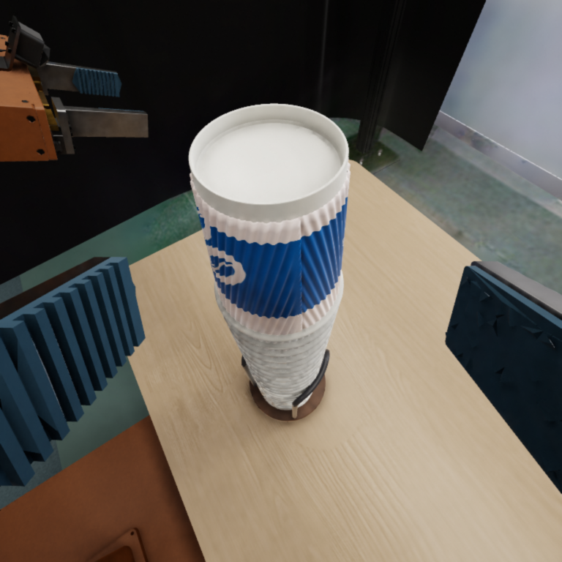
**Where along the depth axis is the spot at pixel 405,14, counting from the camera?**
1317 millimetres

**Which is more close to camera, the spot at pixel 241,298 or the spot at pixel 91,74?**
the spot at pixel 241,298

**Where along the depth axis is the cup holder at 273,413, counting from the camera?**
398 millimetres

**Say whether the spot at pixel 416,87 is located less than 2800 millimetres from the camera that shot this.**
yes

